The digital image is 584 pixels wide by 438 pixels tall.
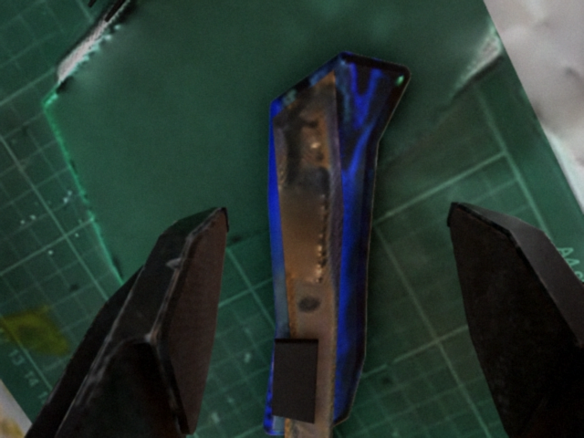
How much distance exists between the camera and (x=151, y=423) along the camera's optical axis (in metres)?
0.067

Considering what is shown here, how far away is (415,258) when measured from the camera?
0.152 metres

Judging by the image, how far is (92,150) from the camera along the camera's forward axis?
15.0 cm

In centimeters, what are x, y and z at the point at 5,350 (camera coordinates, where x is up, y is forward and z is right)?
(-5.1, 16.6, -11.2)

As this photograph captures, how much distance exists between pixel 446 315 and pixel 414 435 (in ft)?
0.163

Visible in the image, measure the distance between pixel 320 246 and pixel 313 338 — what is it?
0.102 ft

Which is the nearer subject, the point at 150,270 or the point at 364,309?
the point at 150,270

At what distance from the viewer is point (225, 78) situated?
0.144m

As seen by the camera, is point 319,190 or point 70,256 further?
point 70,256

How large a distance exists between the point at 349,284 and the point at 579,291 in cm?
8.0

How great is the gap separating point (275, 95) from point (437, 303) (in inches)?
3.68

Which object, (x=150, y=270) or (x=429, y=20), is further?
(x=429, y=20)

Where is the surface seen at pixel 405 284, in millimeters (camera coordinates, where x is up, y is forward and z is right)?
(-23, 153, 41)

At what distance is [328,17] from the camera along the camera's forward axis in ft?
0.456

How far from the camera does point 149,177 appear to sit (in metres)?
0.151

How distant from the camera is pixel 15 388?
0.168 m

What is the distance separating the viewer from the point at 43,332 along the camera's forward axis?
6.44 inches
